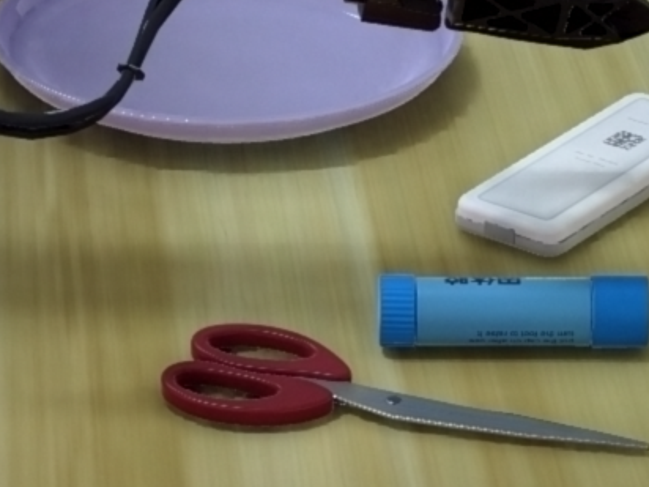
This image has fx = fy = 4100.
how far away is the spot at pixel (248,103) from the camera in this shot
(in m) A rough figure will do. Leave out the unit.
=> 1.7
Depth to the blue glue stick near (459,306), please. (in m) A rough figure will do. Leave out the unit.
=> 1.5
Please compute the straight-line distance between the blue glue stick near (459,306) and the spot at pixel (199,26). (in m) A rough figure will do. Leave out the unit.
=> 0.3
